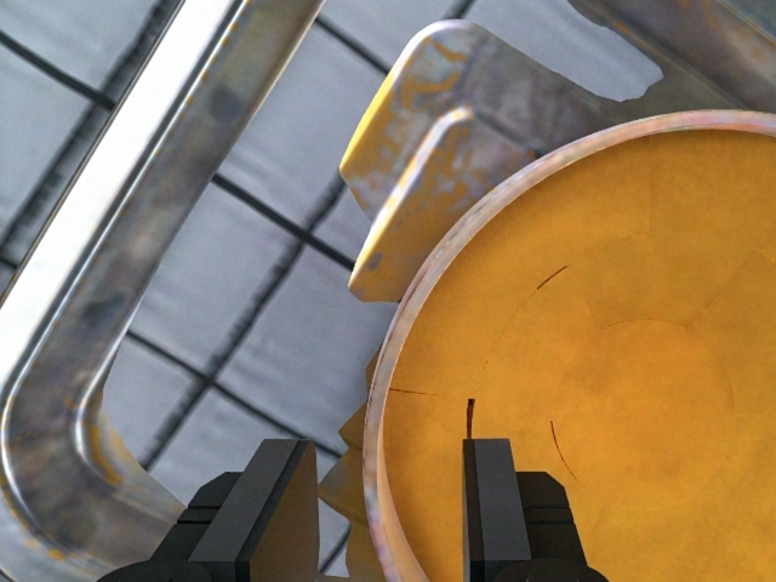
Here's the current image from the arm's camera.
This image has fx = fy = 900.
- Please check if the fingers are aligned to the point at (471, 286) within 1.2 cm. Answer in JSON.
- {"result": false}
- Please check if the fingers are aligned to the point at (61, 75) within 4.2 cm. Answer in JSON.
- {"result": false}
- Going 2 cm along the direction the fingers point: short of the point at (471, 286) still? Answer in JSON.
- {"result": true}
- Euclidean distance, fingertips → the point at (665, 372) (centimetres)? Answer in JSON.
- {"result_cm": 7.1}
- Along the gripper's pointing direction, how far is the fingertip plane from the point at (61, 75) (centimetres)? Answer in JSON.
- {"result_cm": 6.4}
